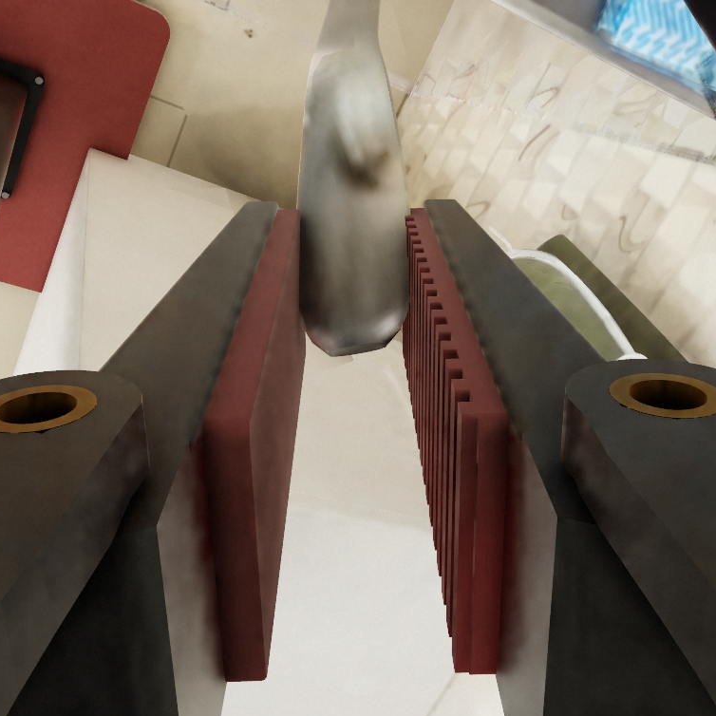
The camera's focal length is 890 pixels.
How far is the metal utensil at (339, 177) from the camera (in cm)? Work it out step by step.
Physical size ≈ 1.6 cm
Edge pixels: (298, 179), (406, 176)
Apparent size = √((406 - 298)² + (179 - 176)²) = 108 px
Depth = focal length × physical size / apparent size = 890 × 1.6 / 108 = 13.2 cm
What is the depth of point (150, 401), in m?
0.059
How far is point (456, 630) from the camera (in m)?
0.065
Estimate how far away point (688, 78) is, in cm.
52.5
